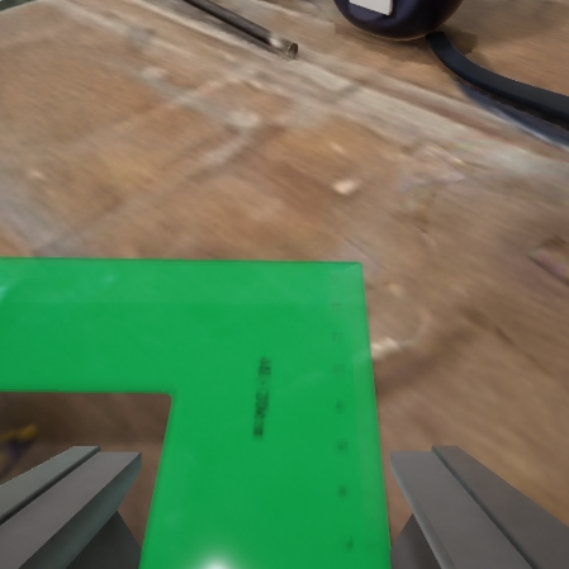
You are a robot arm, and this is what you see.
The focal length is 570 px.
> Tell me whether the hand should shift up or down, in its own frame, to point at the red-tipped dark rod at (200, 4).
up
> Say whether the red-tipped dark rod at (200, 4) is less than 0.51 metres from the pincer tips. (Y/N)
Y
